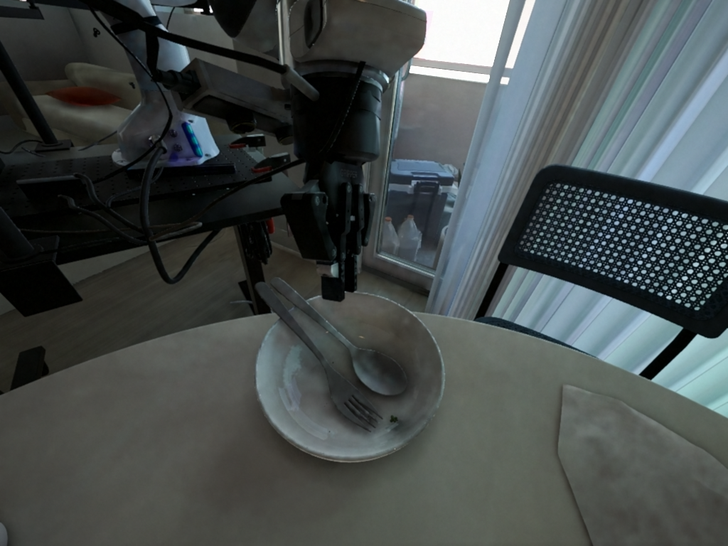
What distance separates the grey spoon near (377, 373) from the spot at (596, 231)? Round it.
~26 inches

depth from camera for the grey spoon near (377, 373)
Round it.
~12 inches

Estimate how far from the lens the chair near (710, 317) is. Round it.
~23 inches

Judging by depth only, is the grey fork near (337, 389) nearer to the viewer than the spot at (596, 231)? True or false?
true

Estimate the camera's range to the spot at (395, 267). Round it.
~62 inches

